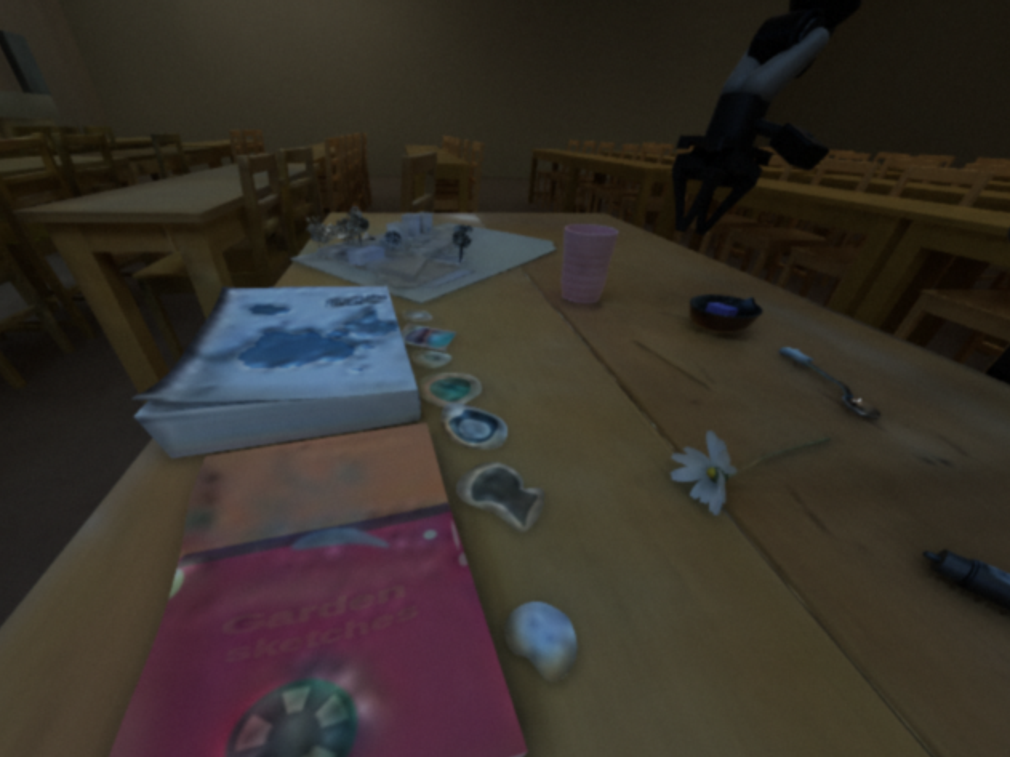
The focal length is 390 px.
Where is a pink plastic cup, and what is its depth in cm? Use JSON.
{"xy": [577, 269], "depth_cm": 58.3}
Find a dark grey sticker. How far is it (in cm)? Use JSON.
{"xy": [519, 509], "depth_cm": 27.5}
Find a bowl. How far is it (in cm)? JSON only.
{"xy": [697, 317], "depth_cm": 53.4}
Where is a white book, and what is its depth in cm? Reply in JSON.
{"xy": [327, 373], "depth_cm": 35.6}
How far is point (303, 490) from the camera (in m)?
0.261
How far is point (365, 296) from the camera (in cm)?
51.7
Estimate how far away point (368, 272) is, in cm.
69.8
